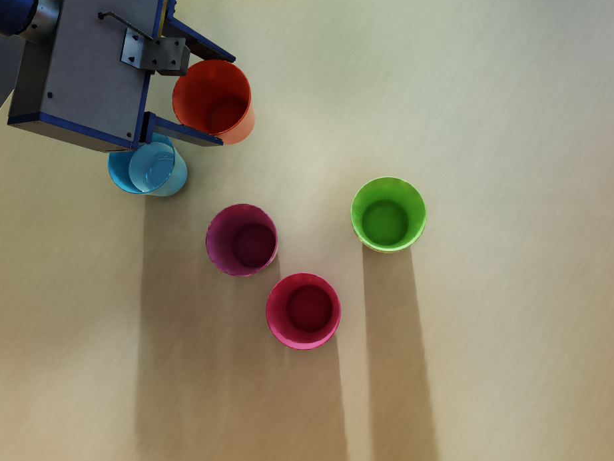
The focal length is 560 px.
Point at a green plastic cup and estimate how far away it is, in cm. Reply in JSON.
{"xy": [383, 202], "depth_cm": 65.5}
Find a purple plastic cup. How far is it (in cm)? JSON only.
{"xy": [232, 252], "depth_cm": 66.9}
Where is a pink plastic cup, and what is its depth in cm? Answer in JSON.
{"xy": [290, 316], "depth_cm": 65.2}
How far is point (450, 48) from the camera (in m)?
0.711
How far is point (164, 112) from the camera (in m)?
0.727
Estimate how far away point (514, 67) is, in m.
0.698
